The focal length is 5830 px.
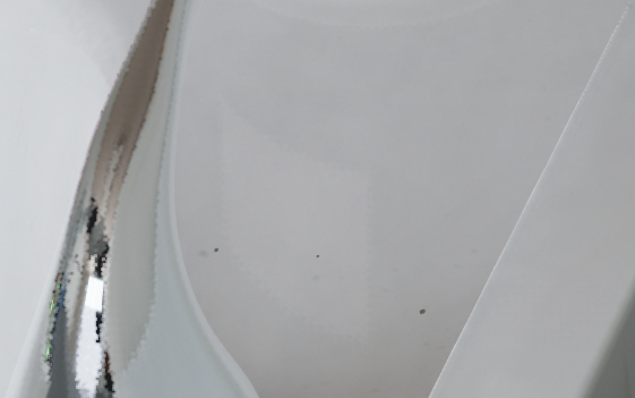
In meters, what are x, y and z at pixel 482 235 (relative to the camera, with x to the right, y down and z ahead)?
(0.023, 0.005, 0.825)

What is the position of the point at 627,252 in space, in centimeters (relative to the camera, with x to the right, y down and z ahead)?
(3.8, 0.6, 70.6)

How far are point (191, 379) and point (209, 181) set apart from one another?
0.391ft

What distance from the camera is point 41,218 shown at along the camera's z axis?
889 mm

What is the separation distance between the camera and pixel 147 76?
28.82 inches

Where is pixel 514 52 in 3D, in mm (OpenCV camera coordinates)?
(29, -22, 862)

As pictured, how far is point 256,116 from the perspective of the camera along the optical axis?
2.801ft

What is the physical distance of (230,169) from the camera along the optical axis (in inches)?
33.20

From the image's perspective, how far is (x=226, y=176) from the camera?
0.842 metres

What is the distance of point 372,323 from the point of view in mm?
810

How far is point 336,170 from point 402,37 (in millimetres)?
34

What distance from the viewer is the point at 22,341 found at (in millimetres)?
893

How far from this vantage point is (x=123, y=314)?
0.719 meters

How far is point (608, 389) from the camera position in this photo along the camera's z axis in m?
0.695

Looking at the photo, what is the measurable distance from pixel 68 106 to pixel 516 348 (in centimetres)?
20.0
